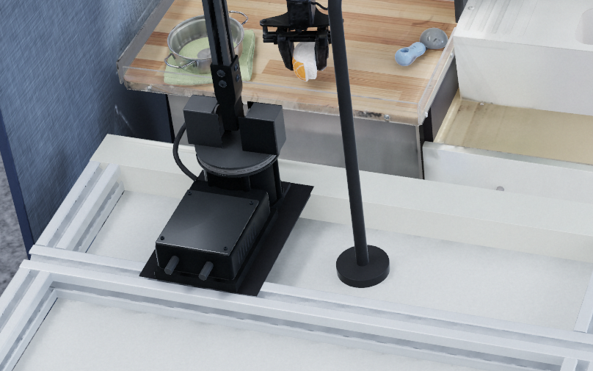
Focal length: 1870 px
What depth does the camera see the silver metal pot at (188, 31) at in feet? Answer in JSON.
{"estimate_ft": 7.8}
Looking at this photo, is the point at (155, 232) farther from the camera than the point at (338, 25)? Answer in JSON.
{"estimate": true}
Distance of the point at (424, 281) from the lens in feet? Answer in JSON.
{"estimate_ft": 6.8}
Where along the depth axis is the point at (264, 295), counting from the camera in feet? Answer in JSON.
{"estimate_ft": 6.7}
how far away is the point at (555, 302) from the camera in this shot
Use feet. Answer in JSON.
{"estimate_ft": 6.6}
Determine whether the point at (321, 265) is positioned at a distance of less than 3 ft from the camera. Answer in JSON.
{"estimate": false}
